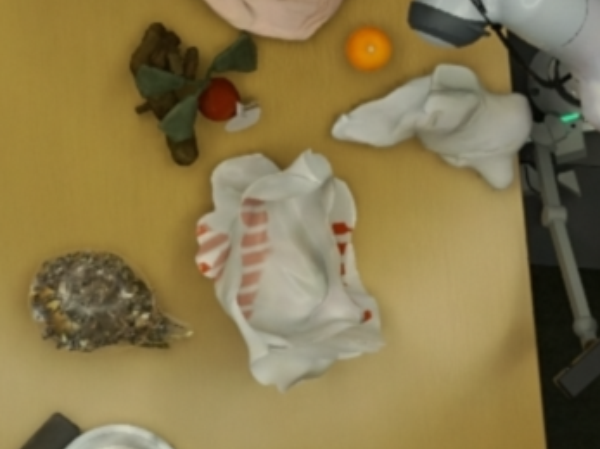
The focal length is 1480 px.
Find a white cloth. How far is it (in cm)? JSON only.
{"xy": [455, 118], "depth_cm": 238.1}
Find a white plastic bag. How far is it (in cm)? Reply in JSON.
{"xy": [274, 215], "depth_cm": 242.4}
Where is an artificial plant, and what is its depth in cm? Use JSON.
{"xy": [211, 104], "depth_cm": 238.1}
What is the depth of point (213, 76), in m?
2.454
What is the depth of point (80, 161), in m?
2.430
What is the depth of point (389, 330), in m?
2.435
